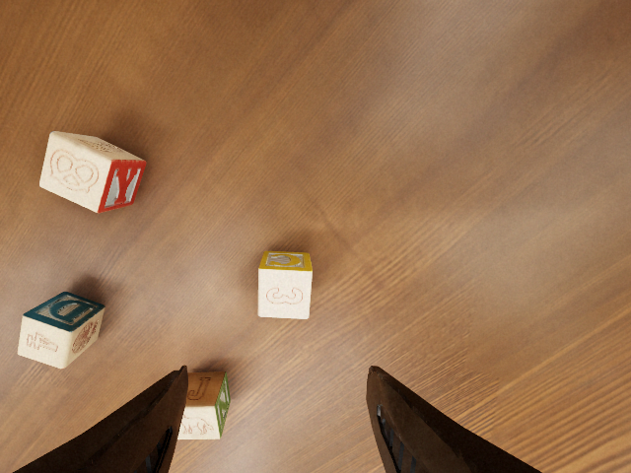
Q: Homework: in the wrist camera image, how far above or below the gripper axis is the white cube near <287, 285>? (Unit: centimeters) Answer in a sentence.
A: Looking through the wrist camera, the vertical separation between the gripper's forward line and the white cube near <287, 285> is 1.0 centimeters up.
Q: how far from the point at <499, 401> are the gripper tips right now
(Unit: centimeters) Answer in a sentence.
A: Measured at the fingertips, my distance to the point at <499, 401> is 21.5 centimeters.
Q: lateral delta fingertips to the white cube near <287, 285>
(Unit: centimeters) Answer in a sentence.
A: I need to move sideways to line up with the white cube near <287, 285>, and the move is 0.5 centimeters to the right.
Q: Along the line the hand is pointing, how far ahead of the fingertips does the white cube near <287, 285> lie? (Unit: centimeters) Answer in a sentence.
A: Moving straight along its axis, the tool tip reaches the level of the white cube near <287, 285> after 5.6 centimeters.
Q: gripper has to go left to reach the point at <124, 332>? (yes/no)
A: yes
